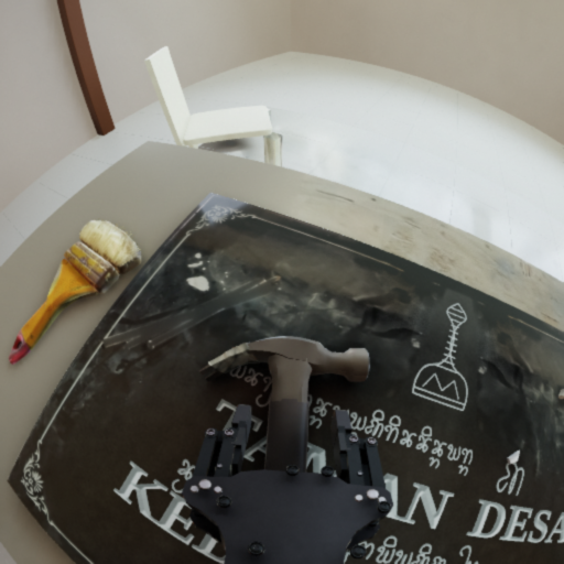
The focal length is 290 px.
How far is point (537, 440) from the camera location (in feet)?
0.538

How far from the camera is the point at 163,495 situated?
0.160m

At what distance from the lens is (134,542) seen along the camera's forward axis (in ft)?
0.440

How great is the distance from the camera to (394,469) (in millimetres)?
171

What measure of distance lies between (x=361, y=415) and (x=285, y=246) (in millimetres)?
178

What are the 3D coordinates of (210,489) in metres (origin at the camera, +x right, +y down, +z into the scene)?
(-0.030, 0.088, 0.099)

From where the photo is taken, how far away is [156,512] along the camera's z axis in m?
0.151

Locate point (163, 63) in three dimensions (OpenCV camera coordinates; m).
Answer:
(-0.497, -0.918, 0.903)

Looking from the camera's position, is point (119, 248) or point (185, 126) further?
point (185, 126)

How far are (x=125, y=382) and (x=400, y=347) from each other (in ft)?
0.775

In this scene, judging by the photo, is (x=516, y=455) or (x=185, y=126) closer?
(x=516, y=455)

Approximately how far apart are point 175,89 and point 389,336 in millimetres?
1366

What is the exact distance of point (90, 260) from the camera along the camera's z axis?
29.3cm

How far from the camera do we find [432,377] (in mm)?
211

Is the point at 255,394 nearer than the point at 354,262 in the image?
Yes

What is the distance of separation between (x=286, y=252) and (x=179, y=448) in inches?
8.05

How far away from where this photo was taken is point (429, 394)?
0.203m
